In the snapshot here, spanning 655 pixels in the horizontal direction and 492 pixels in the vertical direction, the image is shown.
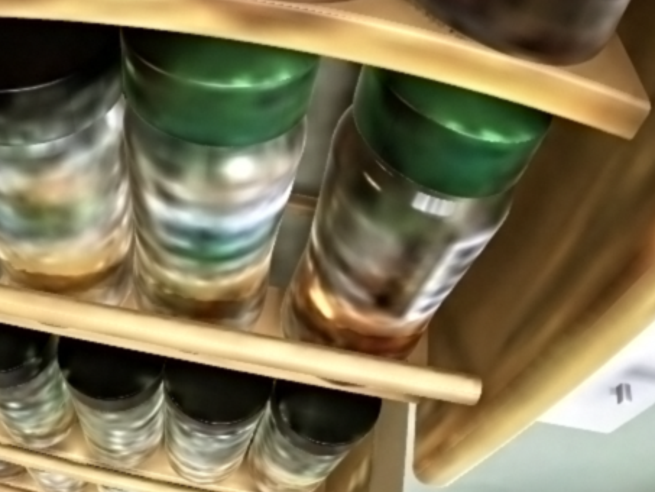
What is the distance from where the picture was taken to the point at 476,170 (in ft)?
0.41

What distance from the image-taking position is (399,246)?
144mm

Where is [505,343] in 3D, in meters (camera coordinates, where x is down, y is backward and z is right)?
(0.024, -0.159, 0.047)

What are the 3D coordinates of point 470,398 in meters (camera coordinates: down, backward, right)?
(0.040, -0.167, 0.040)

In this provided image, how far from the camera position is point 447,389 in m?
0.17

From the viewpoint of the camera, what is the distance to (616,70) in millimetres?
114

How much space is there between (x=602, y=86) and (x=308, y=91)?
0.06 meters

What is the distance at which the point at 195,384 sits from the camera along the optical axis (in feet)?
0.82

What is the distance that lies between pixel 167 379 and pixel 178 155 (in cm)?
14.3

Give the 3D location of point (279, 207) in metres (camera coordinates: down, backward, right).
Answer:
(-0.009, -0.156, -0.012)

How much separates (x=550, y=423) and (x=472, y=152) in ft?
0.99

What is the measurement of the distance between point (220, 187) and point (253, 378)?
0.459 ft

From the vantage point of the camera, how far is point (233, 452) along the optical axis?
28.3 centimetres

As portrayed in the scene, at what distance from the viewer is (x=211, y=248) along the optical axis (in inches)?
6.03

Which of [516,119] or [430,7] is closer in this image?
[430,7]

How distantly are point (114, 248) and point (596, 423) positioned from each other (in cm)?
30.9

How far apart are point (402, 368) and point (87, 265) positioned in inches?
3.63

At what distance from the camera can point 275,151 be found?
0.446 feet

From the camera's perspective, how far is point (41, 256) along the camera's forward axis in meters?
0.16
